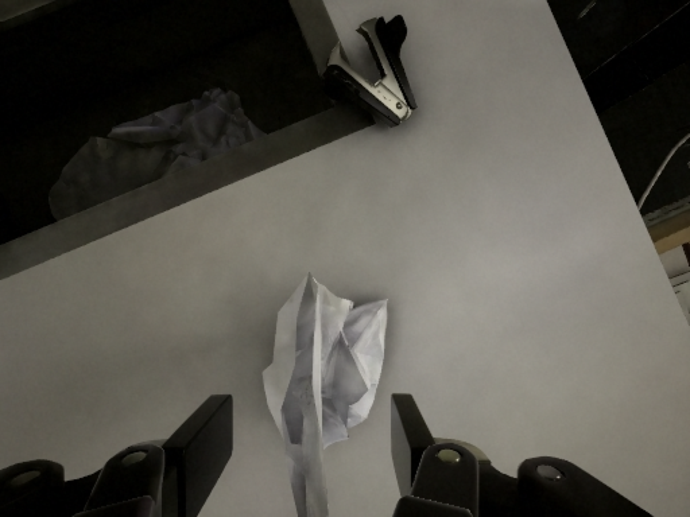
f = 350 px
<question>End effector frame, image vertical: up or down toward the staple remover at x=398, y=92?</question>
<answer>It's up.</answer>
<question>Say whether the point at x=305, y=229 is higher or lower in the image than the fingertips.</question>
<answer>In the image, the point at x=305, y=229 appears higher than the fingertips.</answer>
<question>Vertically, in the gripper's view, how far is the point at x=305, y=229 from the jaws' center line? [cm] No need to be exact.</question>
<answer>Go 7 centimetres up.</answer>
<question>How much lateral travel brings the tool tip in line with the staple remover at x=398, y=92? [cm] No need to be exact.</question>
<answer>I'd say 4 centimetres to the right.</answer>
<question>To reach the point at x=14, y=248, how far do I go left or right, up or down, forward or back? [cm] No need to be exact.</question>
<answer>19 centimetres to the left, 6 centimetres up and 9 centimetres forward in the hand's frame.</answer>
